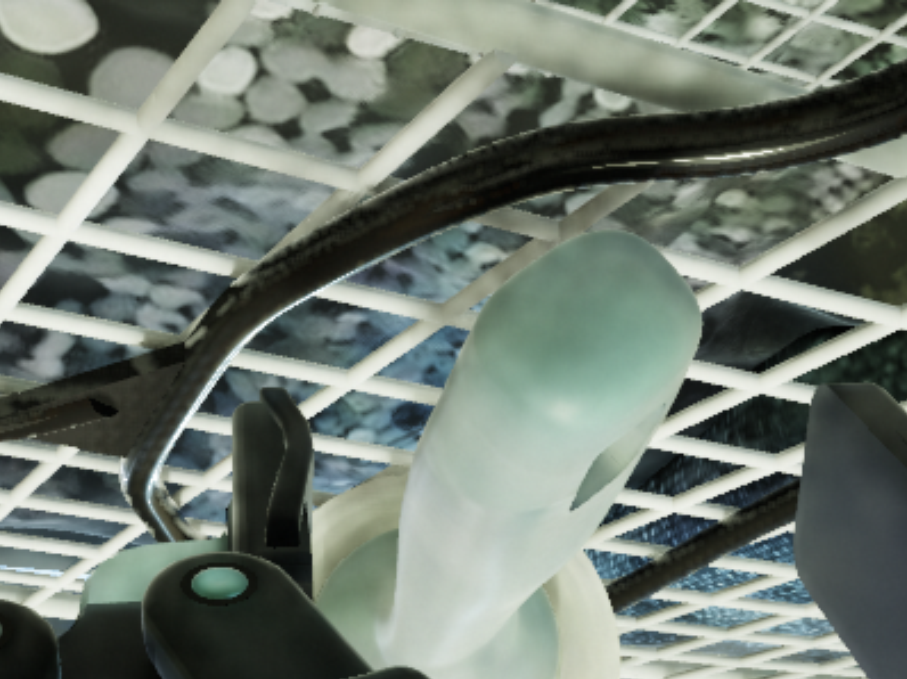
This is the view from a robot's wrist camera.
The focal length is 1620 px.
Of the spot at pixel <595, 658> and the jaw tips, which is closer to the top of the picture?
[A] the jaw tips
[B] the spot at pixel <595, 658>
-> A
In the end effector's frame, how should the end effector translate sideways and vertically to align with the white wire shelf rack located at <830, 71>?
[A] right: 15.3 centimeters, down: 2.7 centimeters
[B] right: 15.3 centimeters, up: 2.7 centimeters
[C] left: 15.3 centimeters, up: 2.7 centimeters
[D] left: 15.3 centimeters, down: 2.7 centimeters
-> A
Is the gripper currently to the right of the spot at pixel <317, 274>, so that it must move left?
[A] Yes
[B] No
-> A
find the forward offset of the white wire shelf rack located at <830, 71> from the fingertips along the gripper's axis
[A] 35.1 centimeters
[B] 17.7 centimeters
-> A
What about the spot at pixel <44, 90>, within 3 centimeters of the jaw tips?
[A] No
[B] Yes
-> A
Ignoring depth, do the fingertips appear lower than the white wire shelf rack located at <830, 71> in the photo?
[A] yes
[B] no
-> A
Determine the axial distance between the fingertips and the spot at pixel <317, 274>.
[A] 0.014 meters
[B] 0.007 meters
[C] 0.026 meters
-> C
